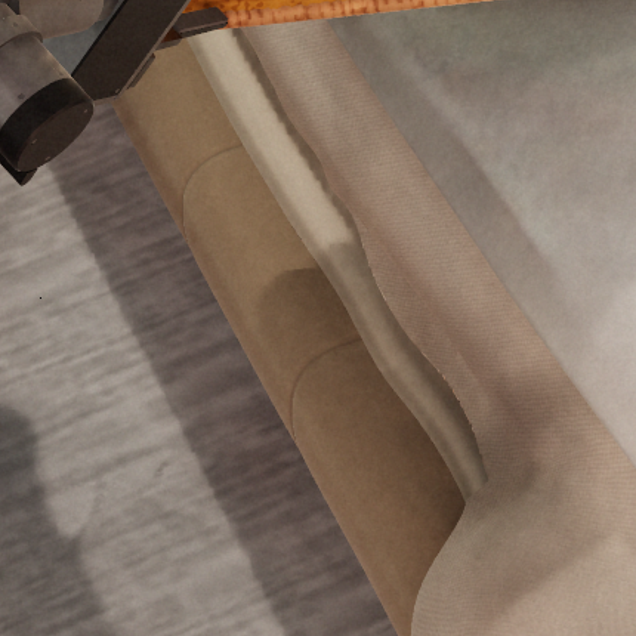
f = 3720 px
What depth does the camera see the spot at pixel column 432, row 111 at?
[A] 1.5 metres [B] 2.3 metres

[B]

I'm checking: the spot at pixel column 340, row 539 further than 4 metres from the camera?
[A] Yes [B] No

[B]

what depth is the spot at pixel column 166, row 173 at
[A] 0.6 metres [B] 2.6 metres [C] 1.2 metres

[B]

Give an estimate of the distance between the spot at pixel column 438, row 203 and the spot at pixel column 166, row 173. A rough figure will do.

0.3 metres

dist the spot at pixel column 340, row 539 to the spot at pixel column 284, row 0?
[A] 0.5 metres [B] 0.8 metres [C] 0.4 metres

[A]

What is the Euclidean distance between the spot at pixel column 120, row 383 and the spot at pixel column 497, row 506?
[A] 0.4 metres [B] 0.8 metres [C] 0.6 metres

[C]

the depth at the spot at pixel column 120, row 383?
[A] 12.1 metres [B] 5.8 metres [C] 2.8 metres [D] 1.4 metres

[C]

